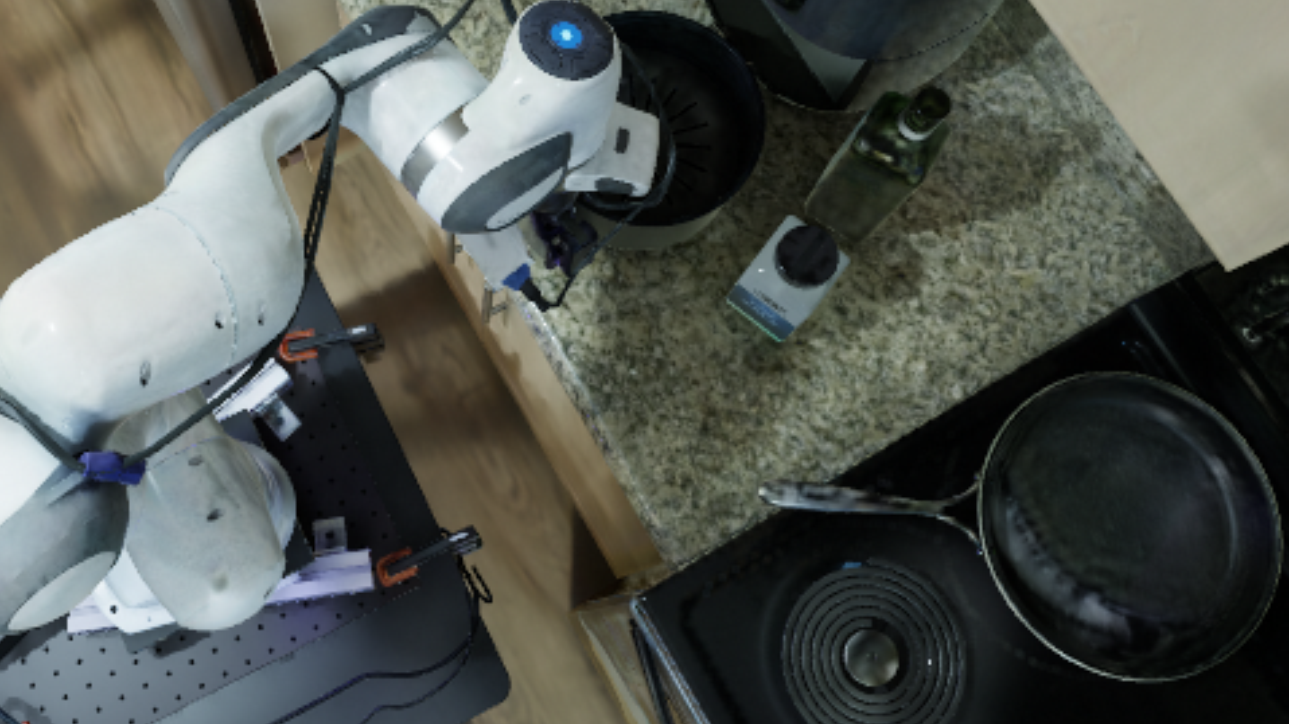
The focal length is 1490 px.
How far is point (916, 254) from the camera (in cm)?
154.2
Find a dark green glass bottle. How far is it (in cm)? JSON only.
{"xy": [846, 208], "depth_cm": 147.3}
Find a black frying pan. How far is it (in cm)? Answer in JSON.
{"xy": [1120, 569], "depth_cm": 138.3}
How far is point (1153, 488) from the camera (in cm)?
140.4
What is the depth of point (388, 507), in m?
1.571
